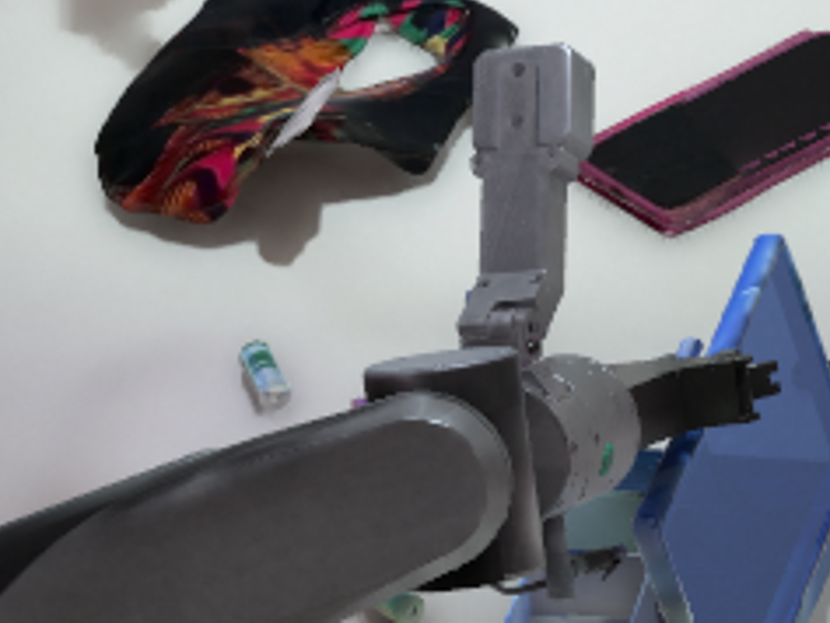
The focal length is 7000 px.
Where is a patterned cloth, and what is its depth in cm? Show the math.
Position in the image: (225, 61)
Edges: (98, 132), (517, 34)
Size in pixels = √((517 − 98)² + (132 − 34)²) = 430 px
Physical size ≈ 20.1 cm
Distance = focal length × physical size / size in pixels = 7000 × 20.1 / 430 = 327.2 cm
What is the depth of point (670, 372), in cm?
271.5
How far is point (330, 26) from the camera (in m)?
3.303
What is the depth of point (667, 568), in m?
2.733
